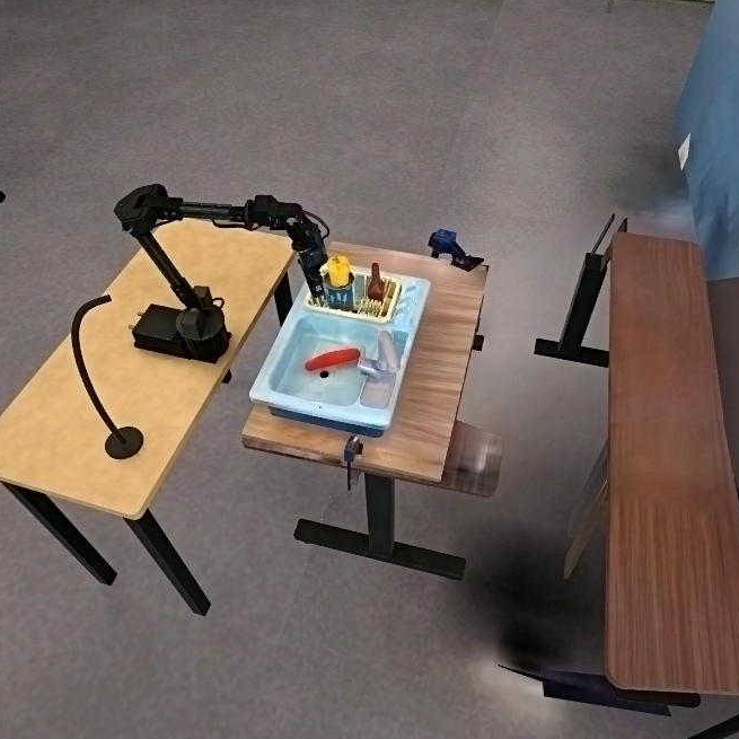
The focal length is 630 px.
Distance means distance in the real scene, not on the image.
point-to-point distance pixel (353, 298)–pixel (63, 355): 0.6 meters
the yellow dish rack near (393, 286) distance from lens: 1.4 meters
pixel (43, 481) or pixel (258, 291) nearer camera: pixel (43, 481)
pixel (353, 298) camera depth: 1.3 meters
